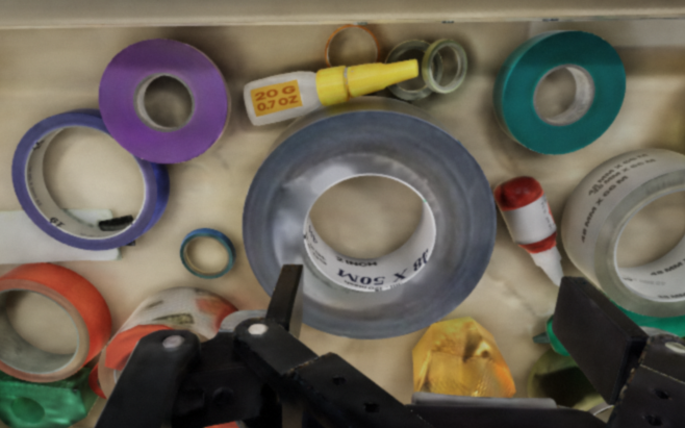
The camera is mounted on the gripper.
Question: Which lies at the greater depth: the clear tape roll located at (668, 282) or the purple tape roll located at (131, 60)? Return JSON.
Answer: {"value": "clear tape roll"}

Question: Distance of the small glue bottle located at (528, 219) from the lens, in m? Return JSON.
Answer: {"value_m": 0.293}

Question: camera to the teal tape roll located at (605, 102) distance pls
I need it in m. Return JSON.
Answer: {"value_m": 0.277}

